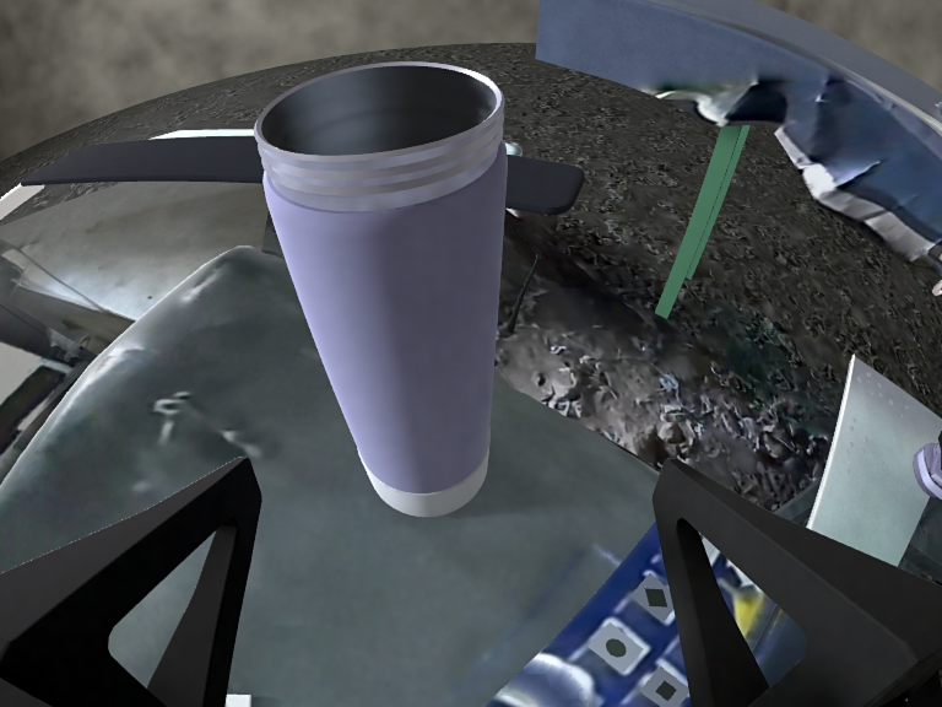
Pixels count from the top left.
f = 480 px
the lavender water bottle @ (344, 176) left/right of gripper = left
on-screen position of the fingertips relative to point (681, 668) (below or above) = above
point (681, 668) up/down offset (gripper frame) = 158 mm down
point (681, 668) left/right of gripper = right
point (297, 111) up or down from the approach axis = up
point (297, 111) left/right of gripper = left
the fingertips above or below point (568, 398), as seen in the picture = below
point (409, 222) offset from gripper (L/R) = 10 mm left
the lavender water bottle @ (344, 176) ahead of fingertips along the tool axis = 19 mm
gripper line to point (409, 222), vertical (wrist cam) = 55 mm up
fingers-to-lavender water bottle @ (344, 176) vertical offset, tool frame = 66 mm up
